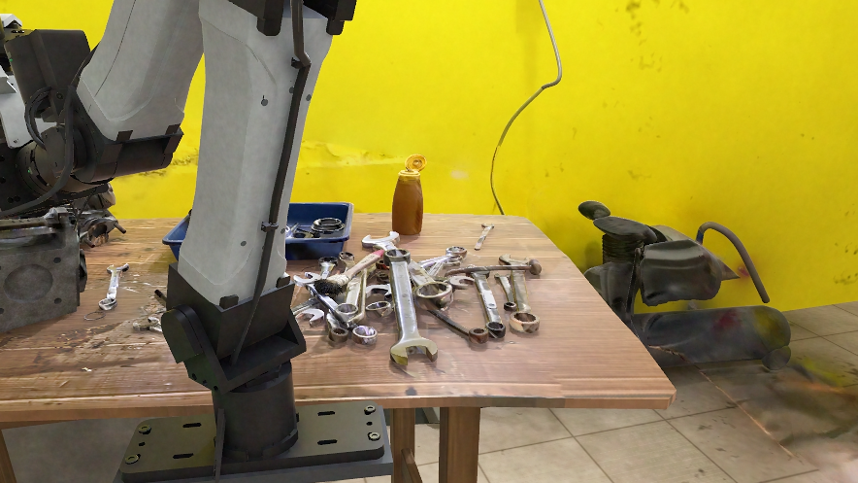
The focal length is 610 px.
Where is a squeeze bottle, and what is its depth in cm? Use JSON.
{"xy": [412, 186], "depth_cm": 102.4}
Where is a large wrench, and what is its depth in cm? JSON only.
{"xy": [444, 296], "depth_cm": 73.0}
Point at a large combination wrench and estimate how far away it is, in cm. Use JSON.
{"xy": [401, 293], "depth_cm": 76.3}
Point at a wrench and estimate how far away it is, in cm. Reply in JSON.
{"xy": [332, 304], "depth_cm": 74.6}
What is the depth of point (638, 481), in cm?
155.5
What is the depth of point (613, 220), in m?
1.90
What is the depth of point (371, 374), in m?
0.63
